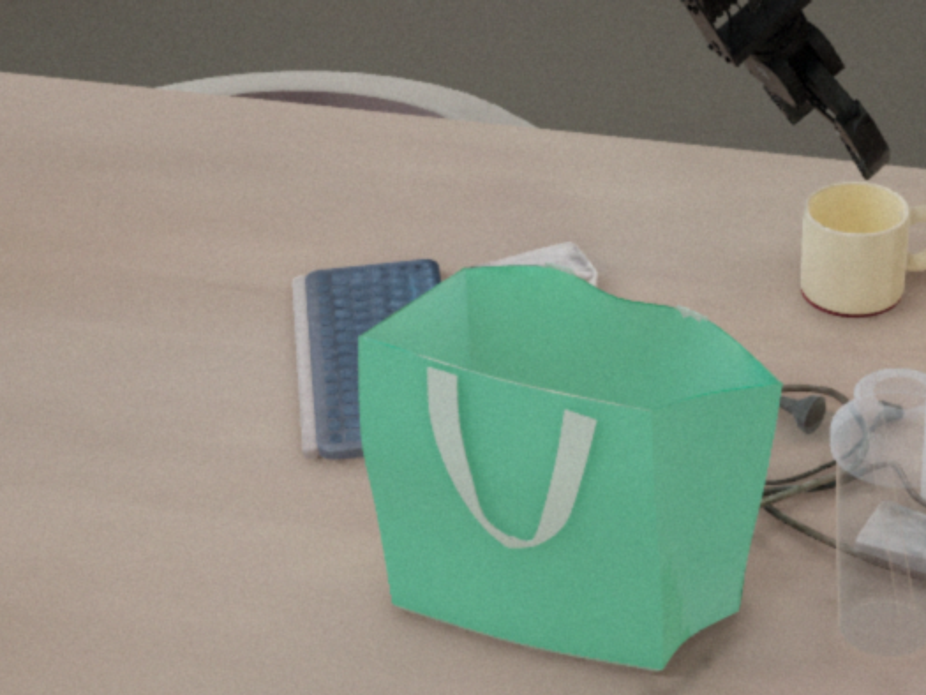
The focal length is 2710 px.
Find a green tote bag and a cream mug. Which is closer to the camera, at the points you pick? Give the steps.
Green tote bag: pixel (642, 484), depth ≈ 187.8 cm
Cream mug: pixel (868, 256), depth ≈ 235.2 cm
Depths: 187.8 < 235.2
Closer to the camera: green tote bag
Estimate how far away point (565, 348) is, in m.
2.009
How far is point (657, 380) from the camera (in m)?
2.010
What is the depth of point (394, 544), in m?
2.031
